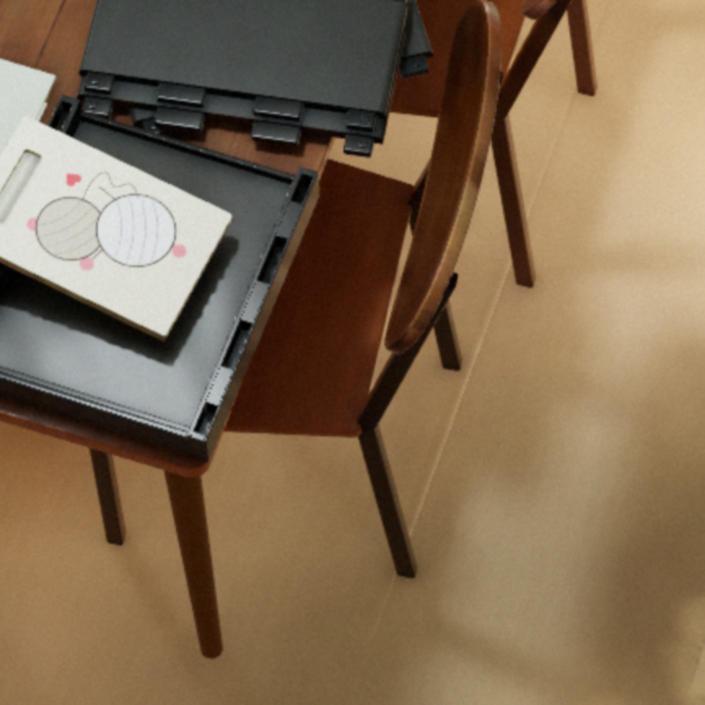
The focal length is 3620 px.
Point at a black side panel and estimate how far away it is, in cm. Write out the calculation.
Position in the image: (297, 61)
Endpoints: (92, 19), (396, 62)
Size in pixels = √((396 - 92)² + (62 - 19)²) = 307 px
Physical size ≈ 37.2 cm
Depth = focal length · physical size / size in pixels = 3620 · 37.2 / 307 = 438.6 cm
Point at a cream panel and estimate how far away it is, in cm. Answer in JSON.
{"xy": [80, 225], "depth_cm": 420.0}
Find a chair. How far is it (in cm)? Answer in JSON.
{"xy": [329, 264], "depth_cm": 459.2}
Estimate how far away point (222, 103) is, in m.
4.33
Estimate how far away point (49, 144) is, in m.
4.24
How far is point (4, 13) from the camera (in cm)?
444.7
